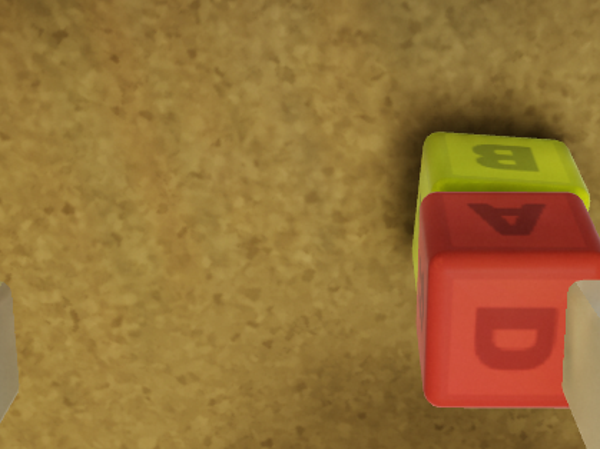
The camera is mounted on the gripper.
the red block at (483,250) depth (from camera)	22.8 cm
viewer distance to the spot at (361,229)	29.9 cm
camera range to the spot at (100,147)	29.3 cm
